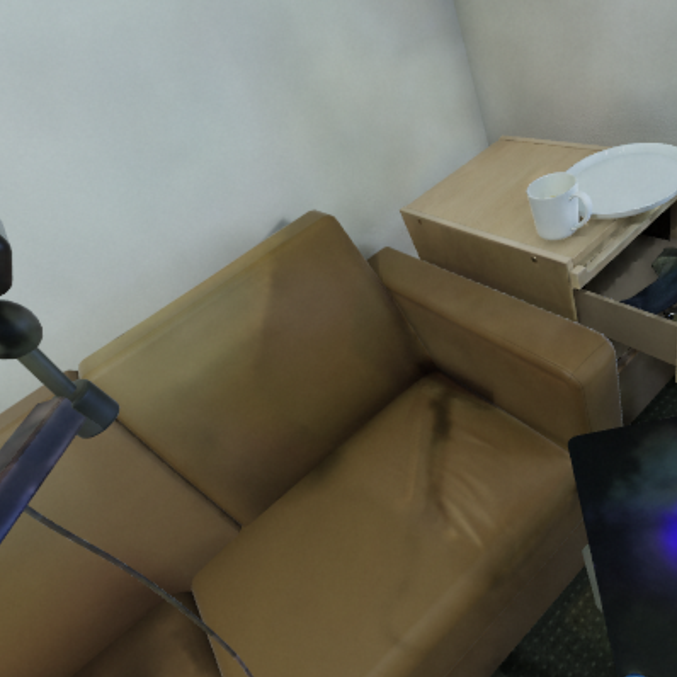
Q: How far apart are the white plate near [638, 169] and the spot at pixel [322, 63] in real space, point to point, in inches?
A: approximately 30.9 inches
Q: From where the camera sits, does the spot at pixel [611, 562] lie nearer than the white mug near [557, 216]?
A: yep
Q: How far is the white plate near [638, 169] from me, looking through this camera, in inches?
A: approximately 34.2 inches
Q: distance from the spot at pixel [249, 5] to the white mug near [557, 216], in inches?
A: approximately 31.5 inches
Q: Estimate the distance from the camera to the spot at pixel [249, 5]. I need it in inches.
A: approximately 44.7 inches
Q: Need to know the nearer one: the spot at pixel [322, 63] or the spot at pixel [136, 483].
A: the spot at pixel [136, 483]
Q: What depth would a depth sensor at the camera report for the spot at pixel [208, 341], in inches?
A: approximately 40.4 inches
